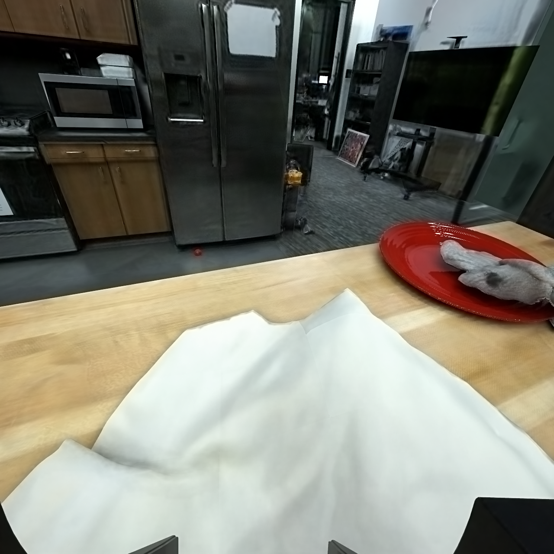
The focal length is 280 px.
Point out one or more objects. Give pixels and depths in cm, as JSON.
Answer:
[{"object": "grey cloth", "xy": [529, 285], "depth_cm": 34.0}]

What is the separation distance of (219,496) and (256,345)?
13.0 centimetres

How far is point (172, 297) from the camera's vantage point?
14.37 inches

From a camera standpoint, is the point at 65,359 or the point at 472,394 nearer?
the point at 472,394

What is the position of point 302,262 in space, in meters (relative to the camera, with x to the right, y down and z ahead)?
(0.041, -0.024, 0.451)

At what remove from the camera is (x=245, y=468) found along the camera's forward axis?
19.6 centimetres

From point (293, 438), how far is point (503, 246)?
52.0 centimetres

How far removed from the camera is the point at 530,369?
30.1 cm

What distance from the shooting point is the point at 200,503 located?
17.8 cm

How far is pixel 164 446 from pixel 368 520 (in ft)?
0.485

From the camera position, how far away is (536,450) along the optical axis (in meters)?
0.196

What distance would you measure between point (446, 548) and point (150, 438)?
20.3 cm

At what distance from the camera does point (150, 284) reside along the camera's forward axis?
384 millimetres

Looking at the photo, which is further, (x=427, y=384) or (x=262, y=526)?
(x=427, y=384)

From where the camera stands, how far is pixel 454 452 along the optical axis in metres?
0.182

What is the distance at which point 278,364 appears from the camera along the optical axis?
0.249 m

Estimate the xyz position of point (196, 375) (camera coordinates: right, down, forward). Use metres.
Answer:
(-0.077, 0.093, 0.264)

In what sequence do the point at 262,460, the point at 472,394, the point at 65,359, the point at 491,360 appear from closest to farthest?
the point at 262,460 < the point at 472,394 < the point at 65,359 < the point at 491,360
